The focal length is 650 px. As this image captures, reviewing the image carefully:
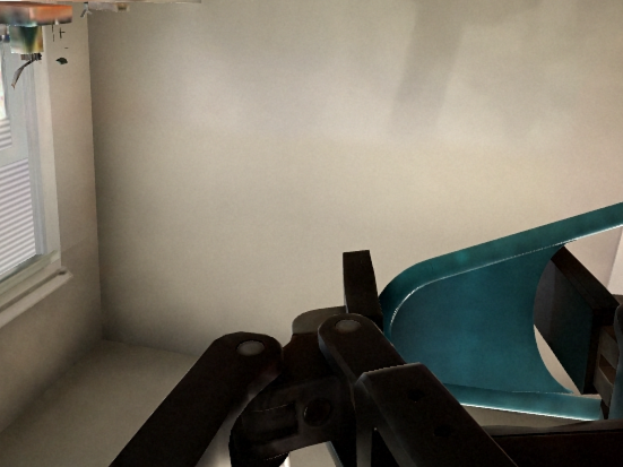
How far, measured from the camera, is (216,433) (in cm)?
9.7

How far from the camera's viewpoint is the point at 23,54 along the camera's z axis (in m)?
1.71

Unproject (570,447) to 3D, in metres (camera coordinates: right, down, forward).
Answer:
(0.038, 0.031, 0.092)

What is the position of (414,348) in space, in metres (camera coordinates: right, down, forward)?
(0.025, 0.028, 0.154)

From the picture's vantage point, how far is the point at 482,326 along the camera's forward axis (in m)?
0.15

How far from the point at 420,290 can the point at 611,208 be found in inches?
1.88

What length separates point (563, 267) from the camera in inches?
5.87

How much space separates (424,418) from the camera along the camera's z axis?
0.09 metres

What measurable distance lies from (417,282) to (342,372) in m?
0.04

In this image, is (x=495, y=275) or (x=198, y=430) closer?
(x=198, y=430)

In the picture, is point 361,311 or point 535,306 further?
point 535,306

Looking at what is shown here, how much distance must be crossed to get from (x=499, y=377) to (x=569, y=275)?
0.03 meters

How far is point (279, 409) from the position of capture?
0.393ft

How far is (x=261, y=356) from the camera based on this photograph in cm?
11.5

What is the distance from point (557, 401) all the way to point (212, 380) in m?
0.10

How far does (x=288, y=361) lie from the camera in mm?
123

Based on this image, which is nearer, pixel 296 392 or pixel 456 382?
pixel 296 392
